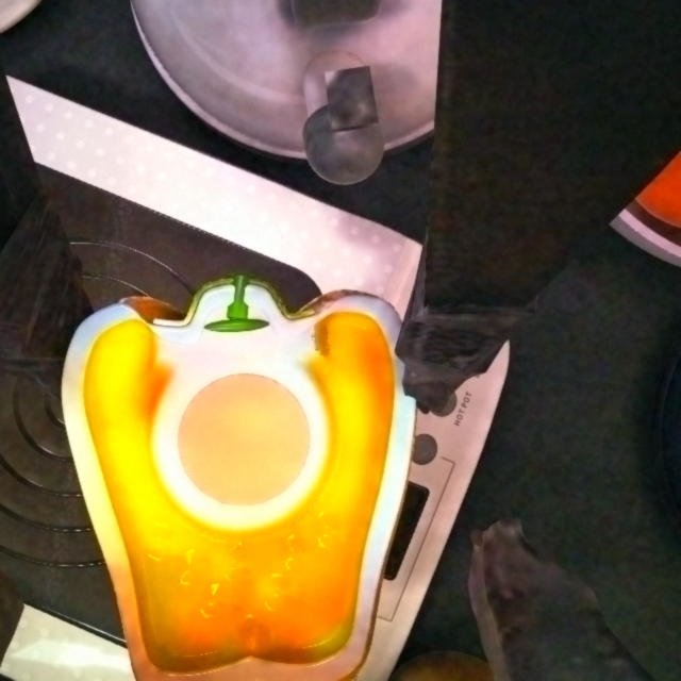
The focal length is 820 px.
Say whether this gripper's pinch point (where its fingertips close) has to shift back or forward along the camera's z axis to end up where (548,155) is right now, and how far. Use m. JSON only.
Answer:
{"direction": "back", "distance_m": 0.046}

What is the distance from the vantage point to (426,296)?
3.40 inches

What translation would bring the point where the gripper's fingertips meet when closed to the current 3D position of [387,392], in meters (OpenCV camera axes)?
(0.019, -0.020, 0.005)

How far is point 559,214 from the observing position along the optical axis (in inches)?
2.77

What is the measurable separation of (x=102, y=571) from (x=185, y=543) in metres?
0.126

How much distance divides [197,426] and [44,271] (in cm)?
3.0

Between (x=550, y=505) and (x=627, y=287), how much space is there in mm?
72

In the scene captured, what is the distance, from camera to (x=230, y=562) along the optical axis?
11.0cm

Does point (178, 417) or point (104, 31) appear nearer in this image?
point (178, 417)

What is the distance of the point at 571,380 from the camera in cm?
25.5

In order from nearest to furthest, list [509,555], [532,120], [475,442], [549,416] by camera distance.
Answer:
[532,120] < [509,555] < [475,442] < [549,416]

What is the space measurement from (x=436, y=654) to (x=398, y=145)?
150 millimetres

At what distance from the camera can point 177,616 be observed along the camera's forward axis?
4.29 inches

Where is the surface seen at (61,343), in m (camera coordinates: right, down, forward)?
(-0.040, 0.000, 0.116)

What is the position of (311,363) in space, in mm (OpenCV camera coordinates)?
(-4, 3, 114)

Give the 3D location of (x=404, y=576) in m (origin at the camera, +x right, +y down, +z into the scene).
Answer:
(0.018, 0.066, 0.230)

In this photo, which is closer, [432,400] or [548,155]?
[548,155]

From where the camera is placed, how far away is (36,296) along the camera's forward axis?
10.9 centimetres

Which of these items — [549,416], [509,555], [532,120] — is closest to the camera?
[532,120]

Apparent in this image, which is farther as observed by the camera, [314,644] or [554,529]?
[554,529]

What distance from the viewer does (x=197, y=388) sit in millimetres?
112

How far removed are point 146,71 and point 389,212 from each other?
92mm

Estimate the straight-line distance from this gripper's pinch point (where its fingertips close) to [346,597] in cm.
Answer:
1.5

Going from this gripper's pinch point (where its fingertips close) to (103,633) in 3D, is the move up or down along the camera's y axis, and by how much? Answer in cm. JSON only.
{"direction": "down", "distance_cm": 5.3}

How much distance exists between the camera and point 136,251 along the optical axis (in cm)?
22.8

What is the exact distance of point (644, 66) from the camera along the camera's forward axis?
5.5cm
